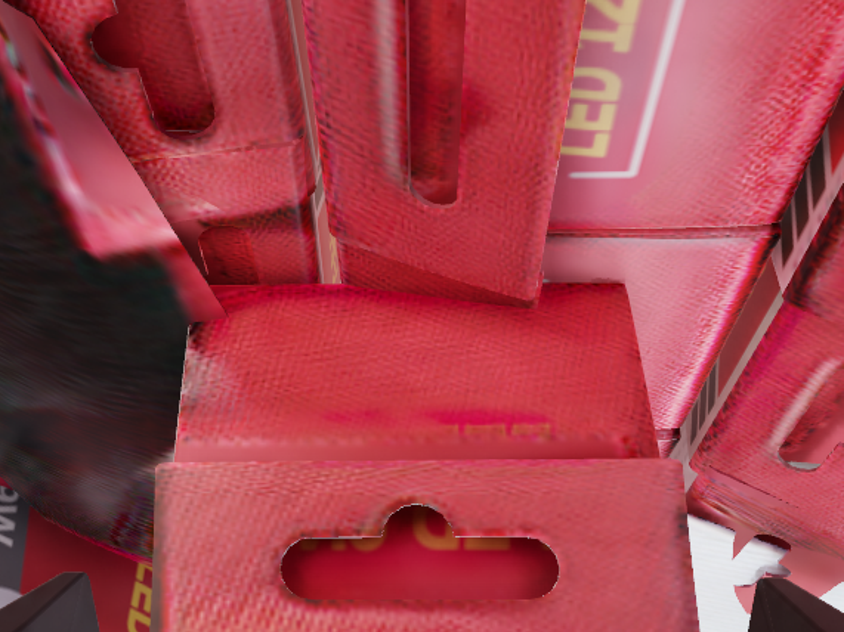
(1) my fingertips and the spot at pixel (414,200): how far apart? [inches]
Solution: About 1.9in.
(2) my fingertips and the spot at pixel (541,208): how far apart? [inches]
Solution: About 2.0in.
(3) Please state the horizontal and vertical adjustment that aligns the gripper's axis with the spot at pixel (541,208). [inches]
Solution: Right: 0.5in, then up: 1.8in.
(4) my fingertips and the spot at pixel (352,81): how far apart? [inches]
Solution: About 2.4in.
